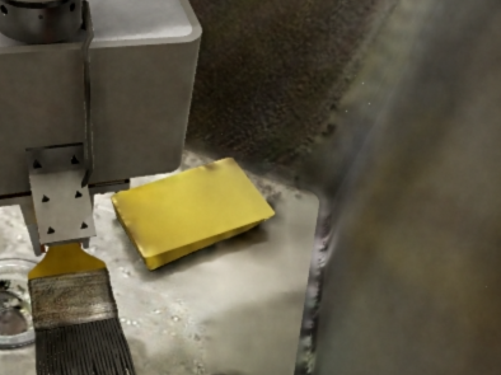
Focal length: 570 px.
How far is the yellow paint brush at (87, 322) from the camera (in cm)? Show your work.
True size ≈ 4.6 cm
Endpoints: (33, 330), (119, 319)
Size in the image = √((119 - 33)² + (330 - 319)²) = 87 px
Distance from the camera = focal length · true size / size in the image = 570 · 4.6 / 87 = 30.1 cm
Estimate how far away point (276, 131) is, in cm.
57.1
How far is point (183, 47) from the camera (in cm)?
24.6
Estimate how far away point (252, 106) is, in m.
0.557
